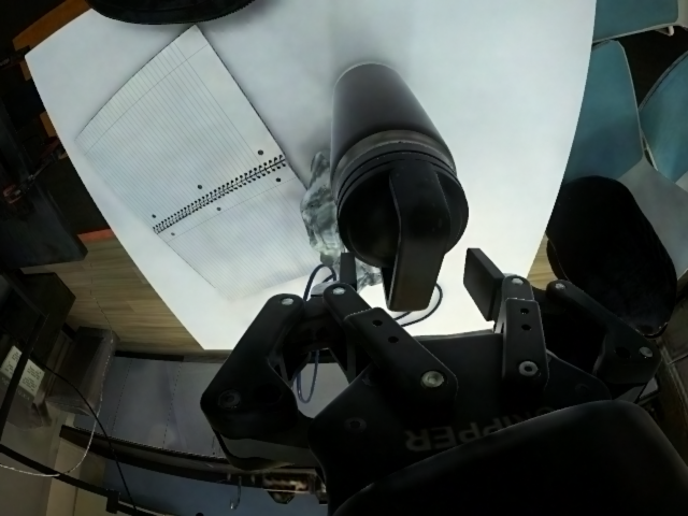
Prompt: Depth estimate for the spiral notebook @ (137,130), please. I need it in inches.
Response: Roughly 13.8 in from the viewpoint.

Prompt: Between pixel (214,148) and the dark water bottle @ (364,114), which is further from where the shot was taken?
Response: pixel (214,148)

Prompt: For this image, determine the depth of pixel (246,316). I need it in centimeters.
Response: That's 66.3 cm.

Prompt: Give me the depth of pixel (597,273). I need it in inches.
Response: Somewhere near 23.1 in.

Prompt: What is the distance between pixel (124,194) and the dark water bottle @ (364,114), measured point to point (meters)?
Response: I get 0.415 m.

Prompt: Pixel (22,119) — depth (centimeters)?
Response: It's about 35.4 cm away.

